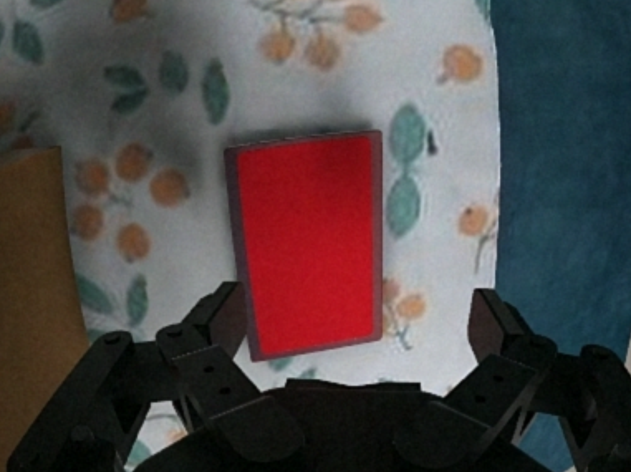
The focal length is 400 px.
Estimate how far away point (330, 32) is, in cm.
18.4
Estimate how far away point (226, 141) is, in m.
0.20
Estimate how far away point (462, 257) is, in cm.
25.7
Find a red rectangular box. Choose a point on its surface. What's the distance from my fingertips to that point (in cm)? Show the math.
Where the fingertips would meet: at (358, 301), depth ≈ 15.5 cm
Red rectangular box: at (333, 201), depth ≈ 20.9 cm
Ahead = object depth - fingertip depth = 20.9 - 15.5 = 5.4 cm
Right of the fingertips ≈ -1.3 cm
Down from the fingertips ≈ -5.2 cm
Total distance = √(ahead² + right² + down²) = √(5.4² + (-1.3)² + (-5.2)²) = 7.6 cm
